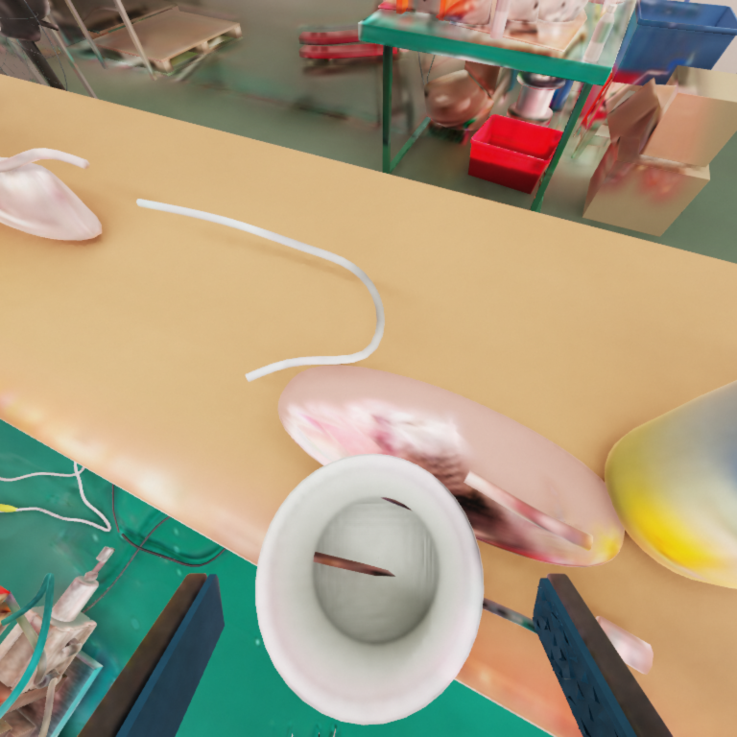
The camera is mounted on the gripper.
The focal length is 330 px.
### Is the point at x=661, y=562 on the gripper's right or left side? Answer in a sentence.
The answer is right.

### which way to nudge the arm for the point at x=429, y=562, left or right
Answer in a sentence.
For the point at x=429, y=562, it's right.

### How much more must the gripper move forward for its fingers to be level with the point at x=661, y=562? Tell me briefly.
About 35 mm along the axis.

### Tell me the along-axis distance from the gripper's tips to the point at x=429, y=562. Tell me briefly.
The point at x=429, y=562: 38 mm.

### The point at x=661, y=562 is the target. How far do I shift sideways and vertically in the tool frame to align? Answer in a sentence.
The alignment correction needed for the point at x=661, y=562 in the gripper's frame is 120 mm to the right and 22 mm down.

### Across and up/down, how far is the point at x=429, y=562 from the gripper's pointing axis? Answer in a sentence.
Go 22 mm to the right and 25 mm down.

